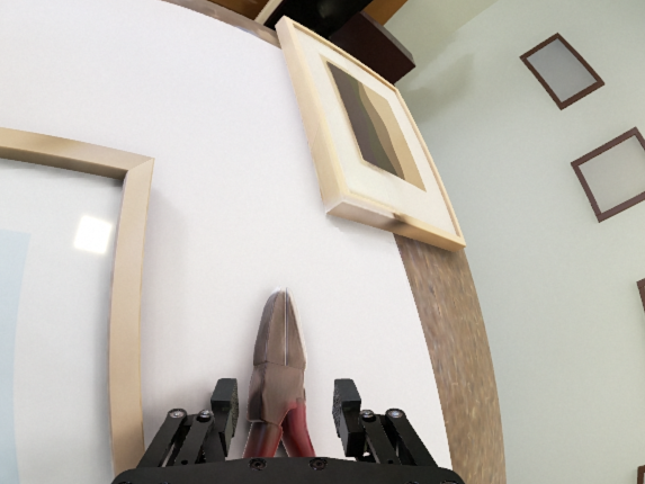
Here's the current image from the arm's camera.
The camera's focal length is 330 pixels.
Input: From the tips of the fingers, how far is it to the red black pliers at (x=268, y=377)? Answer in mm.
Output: 15
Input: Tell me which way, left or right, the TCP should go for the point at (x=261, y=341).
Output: left
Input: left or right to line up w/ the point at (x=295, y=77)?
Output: right
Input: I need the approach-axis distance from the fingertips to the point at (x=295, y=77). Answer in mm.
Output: 177
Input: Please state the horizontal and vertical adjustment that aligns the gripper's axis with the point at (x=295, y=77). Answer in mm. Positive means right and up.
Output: (10, 206)
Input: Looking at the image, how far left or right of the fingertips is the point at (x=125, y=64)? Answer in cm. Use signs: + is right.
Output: -10.4
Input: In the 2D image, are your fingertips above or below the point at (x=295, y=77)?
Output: below
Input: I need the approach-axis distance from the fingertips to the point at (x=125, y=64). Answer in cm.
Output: 7.2
